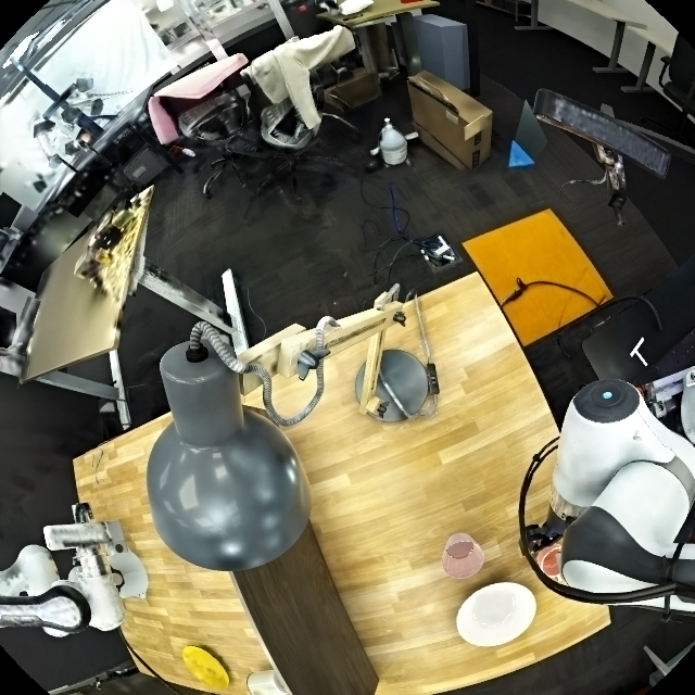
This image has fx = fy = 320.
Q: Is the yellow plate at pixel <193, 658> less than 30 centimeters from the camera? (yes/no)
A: no
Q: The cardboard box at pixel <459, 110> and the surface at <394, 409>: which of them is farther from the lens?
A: the cardboard box at pixel <459, 110>
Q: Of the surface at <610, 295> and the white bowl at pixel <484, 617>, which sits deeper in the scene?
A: the surface at <610, 295>
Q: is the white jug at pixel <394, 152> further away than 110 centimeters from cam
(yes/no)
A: yes
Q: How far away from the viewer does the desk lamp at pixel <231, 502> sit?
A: 18.7 centimeters
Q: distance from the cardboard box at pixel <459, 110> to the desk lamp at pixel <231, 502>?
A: 192.4 centimeters
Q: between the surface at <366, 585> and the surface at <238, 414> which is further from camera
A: the surface at <366, 585>
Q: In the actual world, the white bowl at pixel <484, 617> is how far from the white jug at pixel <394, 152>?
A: 206.3 centimeters
